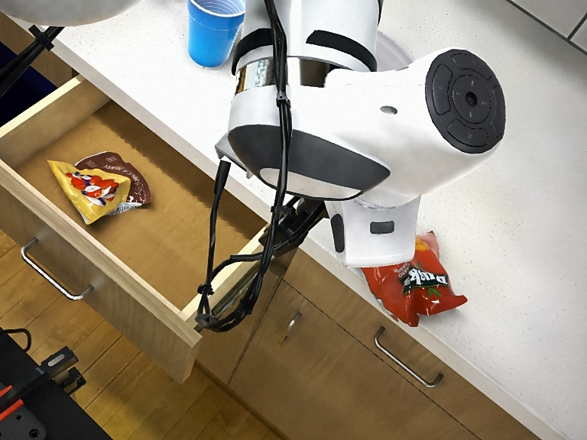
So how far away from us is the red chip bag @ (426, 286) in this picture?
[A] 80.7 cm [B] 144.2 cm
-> A
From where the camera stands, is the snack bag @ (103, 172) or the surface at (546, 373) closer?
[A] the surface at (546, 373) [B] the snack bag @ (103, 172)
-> A
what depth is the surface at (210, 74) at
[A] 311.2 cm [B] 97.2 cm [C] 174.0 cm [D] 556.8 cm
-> B
